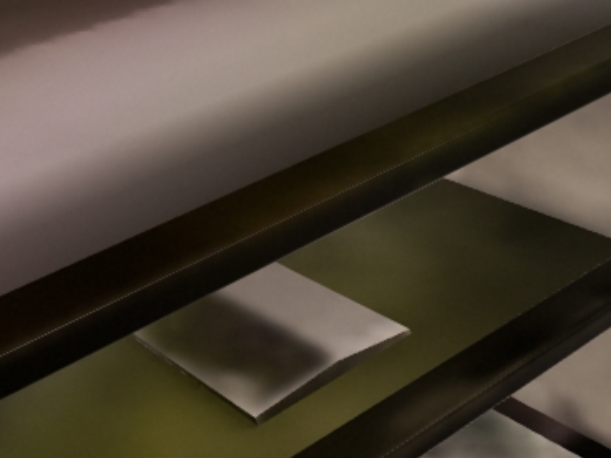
(1) the depth at the surface at 208,183?
A: 16.1 centimetres
B: 28.7 centimetres
Solution: A
(2) what depth is the surface at 557,239 at
A: 125.9 centimetres
B: 57.6 centimetres
C: 12.0 centimetres
D: 26.3 centimetres
Solution: D
(3) please estimate depth for the surface at 537,58
A: 12.2 centimetres
B: 19.0 centimetres
Solution: B
